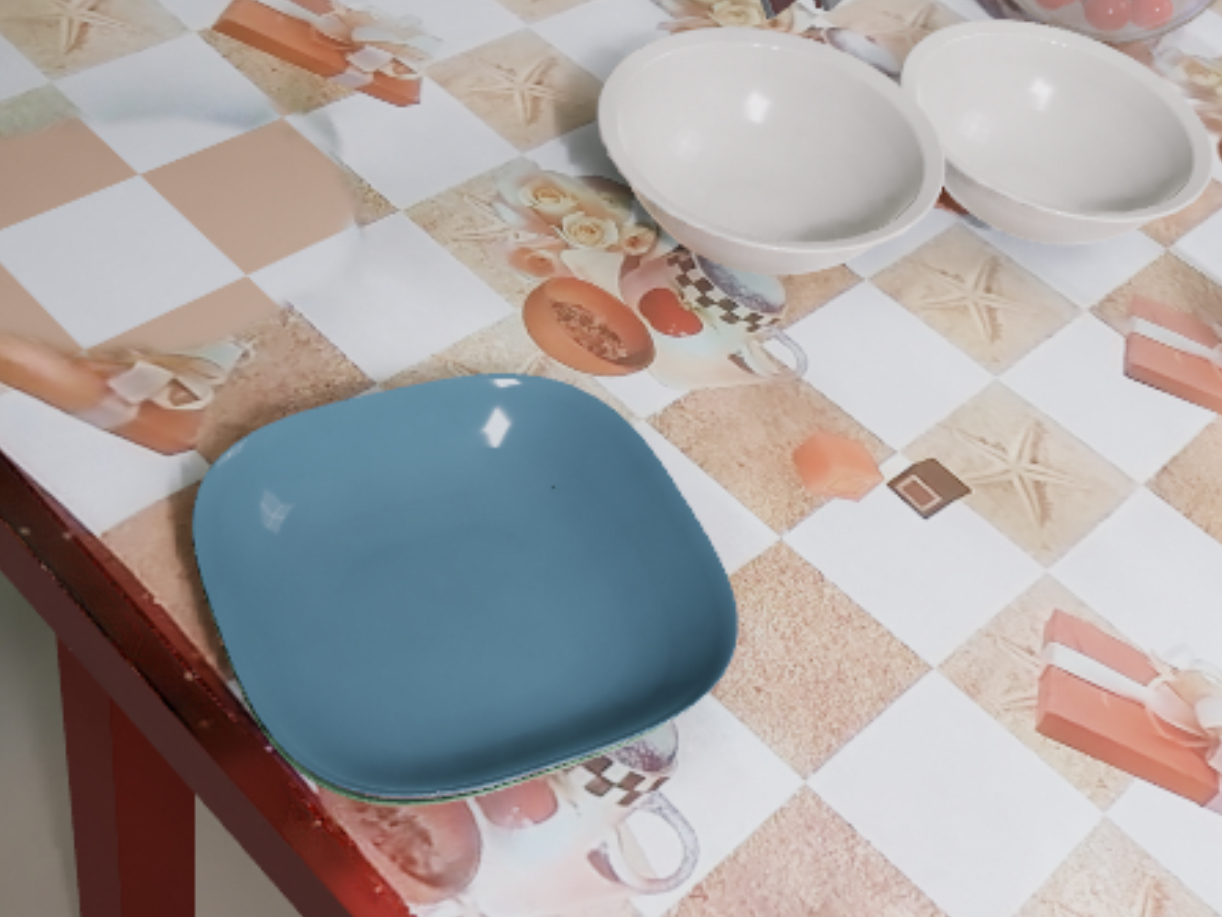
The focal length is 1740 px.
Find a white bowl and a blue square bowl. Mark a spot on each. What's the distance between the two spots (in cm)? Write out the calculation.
White bowl: pixel (1075, 157), depth ≈ 77.3 cm
Blue square bowl: pixel (561, 555), depth ≈ 55.4 cm
Offset across the image ≈ 25.3 cm
Depth offset = 77.3 − 55.4 = 21.9 cm
Total distance = √(offset across the image² + depth offset²) = √(25.3² + 21.9²) = 33.5 cm
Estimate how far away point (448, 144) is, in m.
0.709
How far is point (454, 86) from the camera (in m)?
0.739
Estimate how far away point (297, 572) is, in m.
0.529
